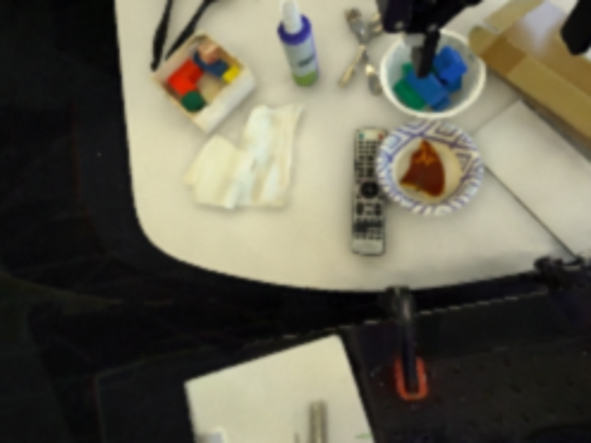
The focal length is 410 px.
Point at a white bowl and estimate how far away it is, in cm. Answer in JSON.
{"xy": [391, 68], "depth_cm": 66.9}
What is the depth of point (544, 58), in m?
0.58
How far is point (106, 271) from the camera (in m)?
1.52
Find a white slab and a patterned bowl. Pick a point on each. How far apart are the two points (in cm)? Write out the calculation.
White slab: at (544, 171), depth ≈ 60.6 cm
Patterned bowl: at (395, 164), depth ≈ 65.9 cm
Gap in the image plane ≈ 20.6 cm
Depth gap = 65.9 − 60.6 = 5.3 cm
Straight-line distance = √(gap in the image plane² + depth gap²) = √(20.6² + 5.3²) = 21.3 cm
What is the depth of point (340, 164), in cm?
68.0
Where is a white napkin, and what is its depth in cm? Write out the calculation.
Position in the image: (264, 125)
Edge pixels: (257, 205), (273, 110)
Size in pixels = √((273 − 257)² + (205 − 110)²) = 96 px
Physical size ≈ 17.4 cm
Depth = focal length × physical size / size in pixels = 410 × 17.4 / 96 = 74.3 cm
